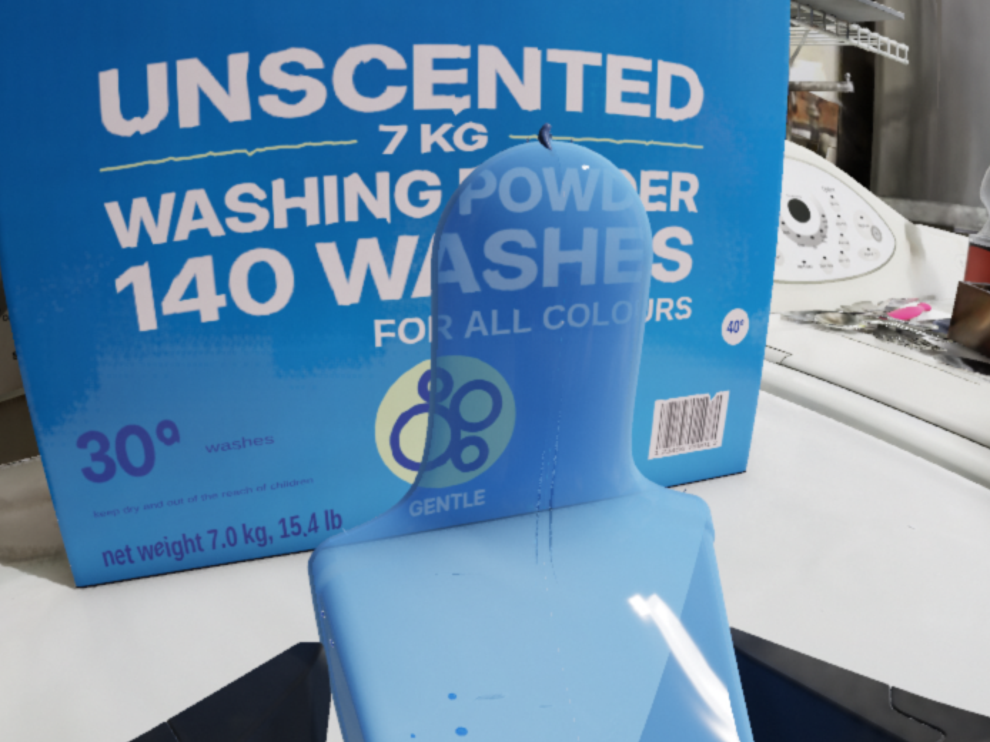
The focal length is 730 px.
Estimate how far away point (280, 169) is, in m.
0.20
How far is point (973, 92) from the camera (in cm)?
82.9
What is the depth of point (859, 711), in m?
0.07
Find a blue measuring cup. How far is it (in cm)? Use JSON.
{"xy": [490, 735], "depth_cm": 8.0}
